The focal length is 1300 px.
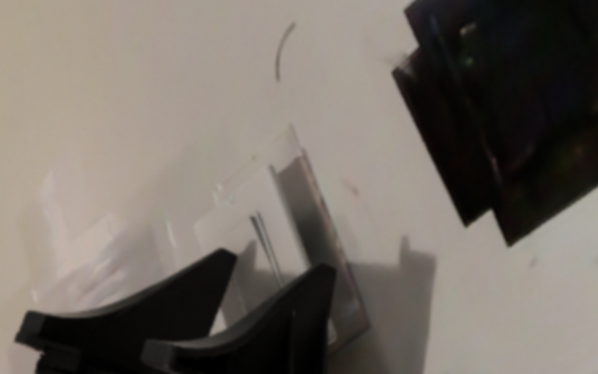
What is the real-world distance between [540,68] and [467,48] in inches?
1.82

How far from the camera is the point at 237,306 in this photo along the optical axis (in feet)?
2.36

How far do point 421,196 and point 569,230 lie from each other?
0.09 metres

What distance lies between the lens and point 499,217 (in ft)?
2.12

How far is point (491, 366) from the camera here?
63.6 cm

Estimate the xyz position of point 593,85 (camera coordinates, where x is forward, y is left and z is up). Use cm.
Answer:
(62.2, -13.8, 4.8)

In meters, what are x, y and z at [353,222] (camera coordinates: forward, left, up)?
(0.709, -0.029, -0.019)

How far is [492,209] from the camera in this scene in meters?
0.65

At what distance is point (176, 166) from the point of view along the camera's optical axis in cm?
81.6

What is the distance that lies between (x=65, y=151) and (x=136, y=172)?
8.3 cm

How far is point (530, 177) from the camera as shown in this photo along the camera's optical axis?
63.7 centimetres

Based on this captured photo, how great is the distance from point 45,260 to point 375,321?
298 millimetres

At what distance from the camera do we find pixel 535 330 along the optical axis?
24.52 inches

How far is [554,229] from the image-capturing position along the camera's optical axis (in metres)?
0.62

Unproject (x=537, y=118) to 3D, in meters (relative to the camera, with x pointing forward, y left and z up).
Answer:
(0.640, -0.115, 0.034)

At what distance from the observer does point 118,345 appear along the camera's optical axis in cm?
65.5
